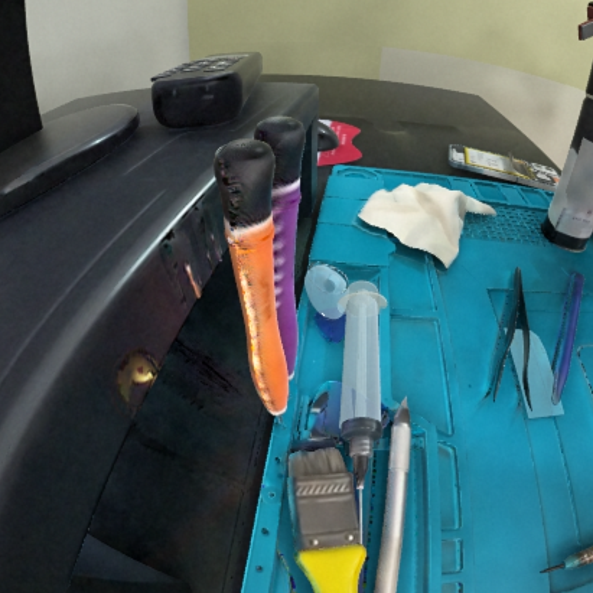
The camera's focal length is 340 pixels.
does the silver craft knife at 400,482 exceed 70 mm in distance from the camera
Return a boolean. true
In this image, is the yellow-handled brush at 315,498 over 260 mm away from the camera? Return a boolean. false
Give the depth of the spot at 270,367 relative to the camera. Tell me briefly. Close to 96 mm.
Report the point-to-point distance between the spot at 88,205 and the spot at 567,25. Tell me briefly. Looks like 1190 mm.
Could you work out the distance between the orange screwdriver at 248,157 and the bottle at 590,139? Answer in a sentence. I'd say 275 mm.
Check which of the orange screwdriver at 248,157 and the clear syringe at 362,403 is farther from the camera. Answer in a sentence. The clear syringe lies farther out.
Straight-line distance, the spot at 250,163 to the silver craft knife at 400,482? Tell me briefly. Close to 124 mm.
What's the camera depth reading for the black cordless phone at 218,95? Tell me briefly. Close to 132 mm.
